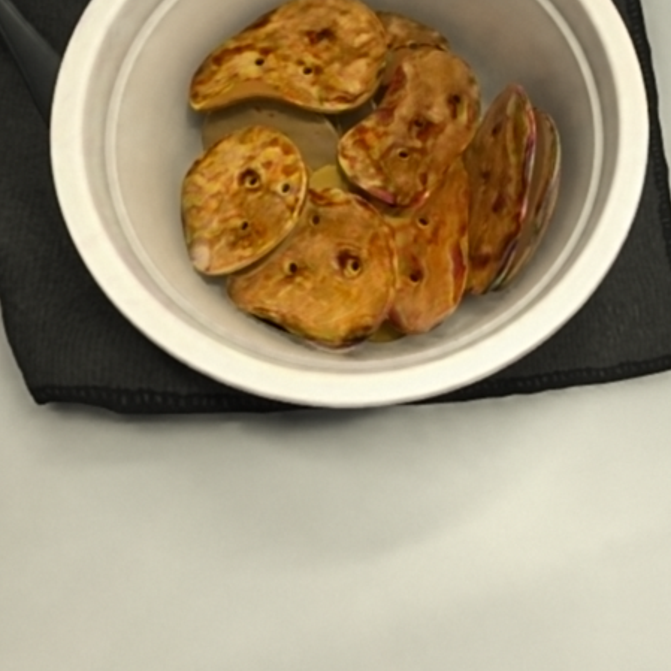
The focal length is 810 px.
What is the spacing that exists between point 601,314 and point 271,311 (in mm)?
105

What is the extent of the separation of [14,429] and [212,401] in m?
0.069

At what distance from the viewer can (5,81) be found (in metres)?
0.299

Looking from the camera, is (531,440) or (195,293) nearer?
(195,293)

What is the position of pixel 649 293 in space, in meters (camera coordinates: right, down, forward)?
(0.103, -0.014, 0.253)

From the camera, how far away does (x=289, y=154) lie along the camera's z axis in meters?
0.240

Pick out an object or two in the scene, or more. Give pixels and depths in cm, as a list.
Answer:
- golden-brown snack (356, 36): 25.4 cm

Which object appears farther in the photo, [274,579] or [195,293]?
[274,579]

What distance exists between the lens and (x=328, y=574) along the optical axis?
0.823ft

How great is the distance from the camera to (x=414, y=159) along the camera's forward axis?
240mm

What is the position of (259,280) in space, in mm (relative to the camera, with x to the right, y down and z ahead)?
(-21, -16, 245)

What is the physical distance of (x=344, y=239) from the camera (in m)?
0.234

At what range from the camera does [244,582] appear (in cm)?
25.4

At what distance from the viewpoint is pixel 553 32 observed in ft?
0.755

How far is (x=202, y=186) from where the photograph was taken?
252 mm

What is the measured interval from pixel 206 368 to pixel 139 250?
0.041 meters

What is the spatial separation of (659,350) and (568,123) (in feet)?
0.254
